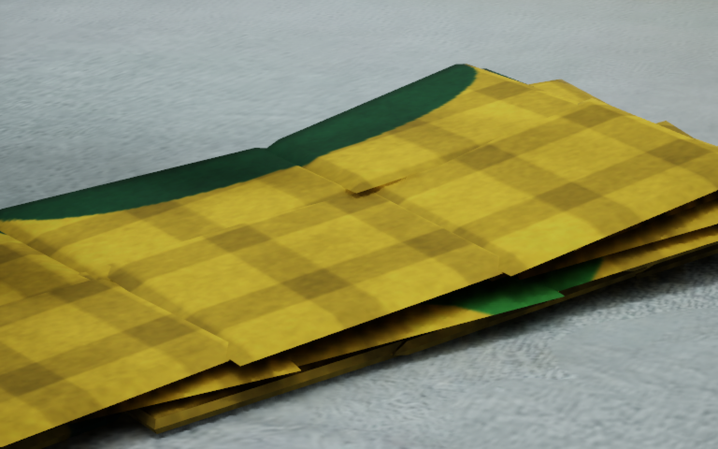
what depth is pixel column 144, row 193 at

67.3 cm.

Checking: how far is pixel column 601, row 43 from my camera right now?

86.8 cm.

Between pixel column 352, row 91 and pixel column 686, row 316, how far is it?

24.0 cm.

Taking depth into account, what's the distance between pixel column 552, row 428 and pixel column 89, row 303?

13.3 cm.

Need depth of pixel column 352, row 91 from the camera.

82.4 cm.

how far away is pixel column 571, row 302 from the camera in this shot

62.8 cm.

